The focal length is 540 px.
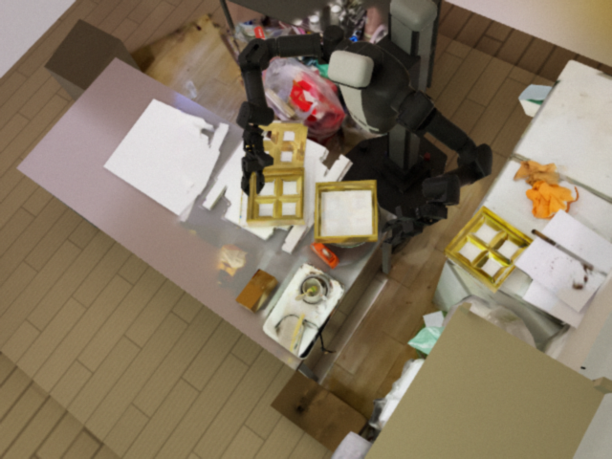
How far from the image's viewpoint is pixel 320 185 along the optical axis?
2.329 metres

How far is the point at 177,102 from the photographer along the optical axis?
2800mm

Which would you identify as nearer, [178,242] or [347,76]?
[347,76]

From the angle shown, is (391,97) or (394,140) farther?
(394,140)

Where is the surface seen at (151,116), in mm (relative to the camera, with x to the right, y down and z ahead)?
(-796, -584, 2777)

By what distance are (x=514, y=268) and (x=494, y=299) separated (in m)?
0.249

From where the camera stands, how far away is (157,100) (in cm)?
280.9

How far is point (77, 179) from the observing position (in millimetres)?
2706

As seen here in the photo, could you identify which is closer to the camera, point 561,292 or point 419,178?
point 561,292

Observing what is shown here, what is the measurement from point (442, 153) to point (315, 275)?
3.919 feet

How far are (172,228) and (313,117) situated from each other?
0.974 metres

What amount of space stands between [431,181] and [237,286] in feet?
3.206

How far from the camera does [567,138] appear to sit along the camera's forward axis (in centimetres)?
240.8

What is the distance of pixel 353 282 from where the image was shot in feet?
7.591

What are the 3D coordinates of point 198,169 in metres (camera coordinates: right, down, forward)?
(-0.523, -0.291, 2.620)

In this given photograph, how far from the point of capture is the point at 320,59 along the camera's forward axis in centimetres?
217.7

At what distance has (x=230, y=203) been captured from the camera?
2.538 metres

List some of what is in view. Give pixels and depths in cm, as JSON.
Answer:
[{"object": "gold divider", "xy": [501, 259], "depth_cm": 221.8}, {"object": "gold box tray", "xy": [344, 220], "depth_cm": 229.6}, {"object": "white heater stand", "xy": [282, 330], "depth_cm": 223.6}, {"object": "white board", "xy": [562, 286], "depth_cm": 203.4}]
